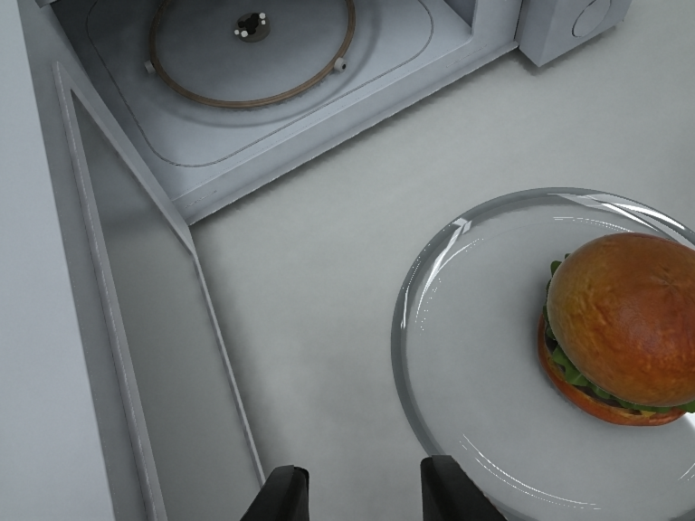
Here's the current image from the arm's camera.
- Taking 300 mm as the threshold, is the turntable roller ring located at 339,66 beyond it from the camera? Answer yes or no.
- Yes.
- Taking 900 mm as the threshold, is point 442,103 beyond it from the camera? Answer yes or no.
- No.
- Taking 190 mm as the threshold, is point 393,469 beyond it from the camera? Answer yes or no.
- Yes.
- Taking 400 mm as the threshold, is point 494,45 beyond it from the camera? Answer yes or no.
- Yes.
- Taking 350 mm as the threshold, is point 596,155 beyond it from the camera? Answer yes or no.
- Yes.
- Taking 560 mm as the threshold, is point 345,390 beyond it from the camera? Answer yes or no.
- No.
